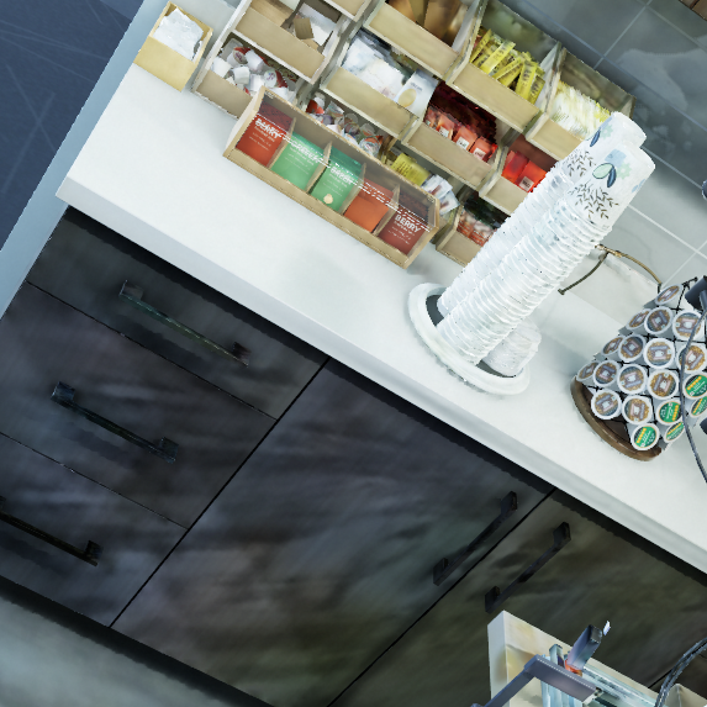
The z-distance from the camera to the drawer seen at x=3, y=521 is 2.0 m.
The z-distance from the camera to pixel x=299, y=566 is 2.0 m.
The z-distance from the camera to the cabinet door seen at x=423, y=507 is 1.9 m.
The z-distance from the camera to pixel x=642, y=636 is 2.1 m.
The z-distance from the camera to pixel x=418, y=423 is 1.8 m.
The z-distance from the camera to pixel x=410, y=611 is 2.1 m.
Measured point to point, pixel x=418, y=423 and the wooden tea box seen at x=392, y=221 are 0.3 m apart.
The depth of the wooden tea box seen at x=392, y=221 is 1.9 m.
